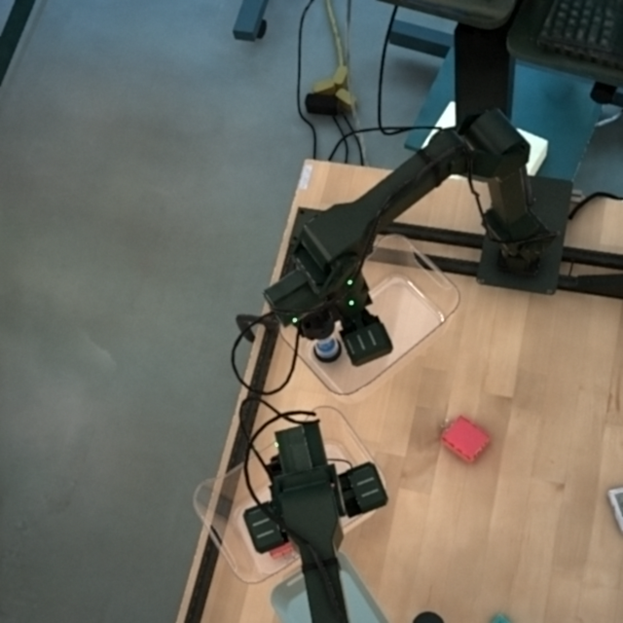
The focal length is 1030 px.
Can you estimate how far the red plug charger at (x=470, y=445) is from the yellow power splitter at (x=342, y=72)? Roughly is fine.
approximately 1.5 m

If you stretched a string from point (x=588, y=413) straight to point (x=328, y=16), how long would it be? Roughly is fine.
approximately 1.7 m

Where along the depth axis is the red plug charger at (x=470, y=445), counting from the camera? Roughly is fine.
approximately 1.5 m

